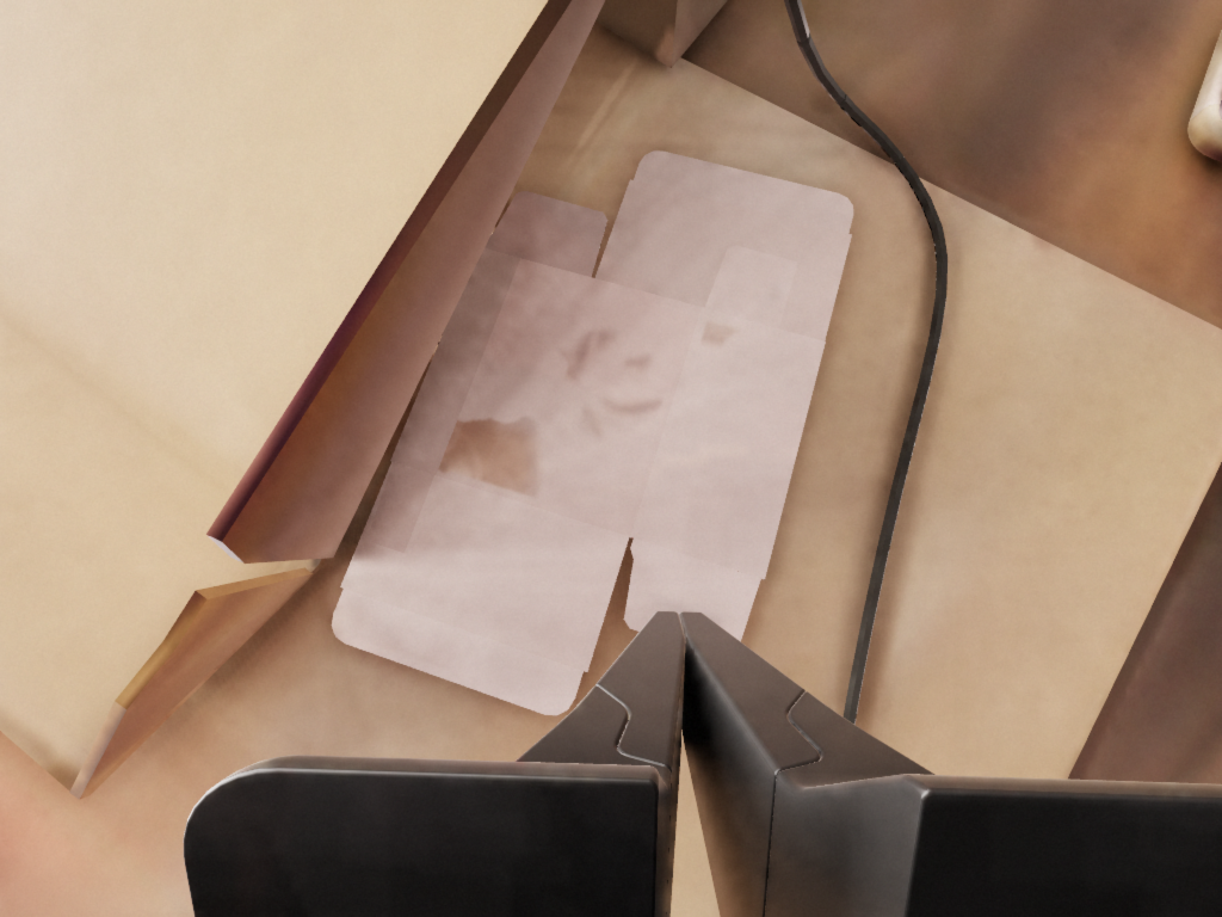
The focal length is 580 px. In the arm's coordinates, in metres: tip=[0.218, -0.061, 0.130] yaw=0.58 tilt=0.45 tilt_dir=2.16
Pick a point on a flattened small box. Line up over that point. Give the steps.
Flattened small box: pixel (613, 436)
Spot straight below the gripper: (656, 622)
Gap right in the picture ≈ -0.013 m
Gap up in the picture ≈ 0.058 m
Picture right, in the arm's axes = (cos(yaw), sin(yaw)) = (cos(0.58), sin(0.58)) = (0.836, 0.548)
Picture up, in the arm's axes = (-sin(yaw), cos(yaw)) = (-0.548, 0.836)
Move = gap right × picture right + gap up × picture up = -0.013 × (0.836, 0.548) + 0.058 × (-0.548, 0.836) = (-0.043, 0.041) m
New position = tip + move = (0.218, -0.061) + (-0.043, 0.041) = (0.175, -0.020) m
Length of the move = √((-0.043)² + 0.041²) = 0.059 m
Lined up already (within 0.02 m)? 0.059 ≥ 0.02, so no
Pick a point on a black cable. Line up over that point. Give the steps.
Black cable: pixel (914, 418)
Spot straight below the gripper: (656, 622)
Gap right in the picture ≈ 0.082 m
Gap up in the picture ≈ 0.065 m
Picture right, in the arm's axes = (cos(yaw), sin(yaw)) = (cos(0.58), sin(0.58)) = (0.836, 0.548)
Picture up, in the arm's axes = (-sin(yaw), cos(yaw)) = (-0.548, 0.836)
Move = gap right × picture right + gap up × picture up = 0.082 × (0.836, 0.548) + 0.065 × (-0.548, 0.836) = (0.033, 0.099) m
New position = tip + move = (0.218, -0.061) + (0.033, 0.099) = (0.251, 0.038) m
Length of the move = √(0.033² + 0.099²) = 0.104 m
Lined up already (within 0.02 m)? 0.104 ≥ 0.02, so no
